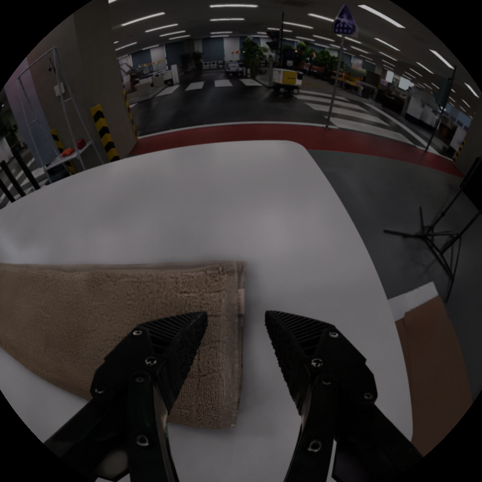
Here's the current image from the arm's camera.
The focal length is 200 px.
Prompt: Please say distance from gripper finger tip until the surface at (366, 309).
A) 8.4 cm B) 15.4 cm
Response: B)

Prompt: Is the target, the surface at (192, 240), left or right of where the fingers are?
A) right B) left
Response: B)

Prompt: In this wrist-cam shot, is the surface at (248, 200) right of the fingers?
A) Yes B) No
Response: A)

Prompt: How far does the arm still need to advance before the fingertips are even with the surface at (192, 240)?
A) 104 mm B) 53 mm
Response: A)

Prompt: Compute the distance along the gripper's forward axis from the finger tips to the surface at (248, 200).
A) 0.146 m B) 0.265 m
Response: A)

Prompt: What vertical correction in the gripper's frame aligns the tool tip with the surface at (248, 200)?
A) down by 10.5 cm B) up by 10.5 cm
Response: B)

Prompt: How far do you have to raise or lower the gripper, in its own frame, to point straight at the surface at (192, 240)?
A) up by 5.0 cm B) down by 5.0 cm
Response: A)

